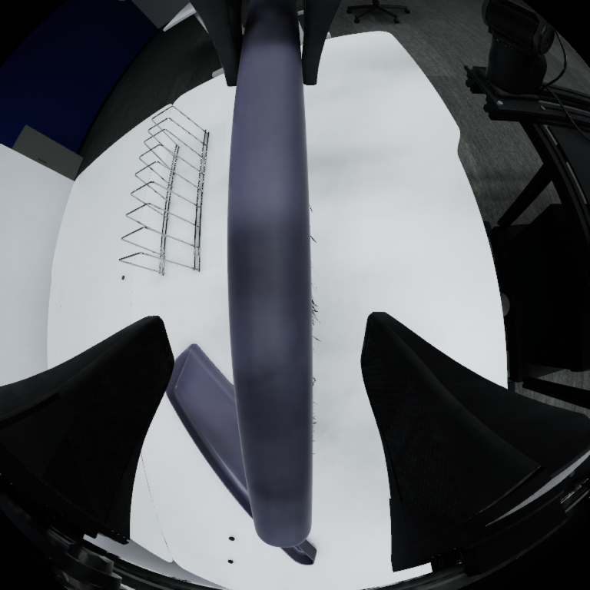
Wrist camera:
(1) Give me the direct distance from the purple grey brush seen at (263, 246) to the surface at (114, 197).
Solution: About 26.9 inches
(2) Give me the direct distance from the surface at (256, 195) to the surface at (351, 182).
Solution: About 11.1 inches
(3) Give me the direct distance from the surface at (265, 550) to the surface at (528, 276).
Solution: About 36.0 inches
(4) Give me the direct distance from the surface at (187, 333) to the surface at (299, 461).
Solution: About 12.7 inches
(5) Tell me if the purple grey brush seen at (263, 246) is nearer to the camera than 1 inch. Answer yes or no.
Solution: No
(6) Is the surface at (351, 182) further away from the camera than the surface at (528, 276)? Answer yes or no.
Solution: No
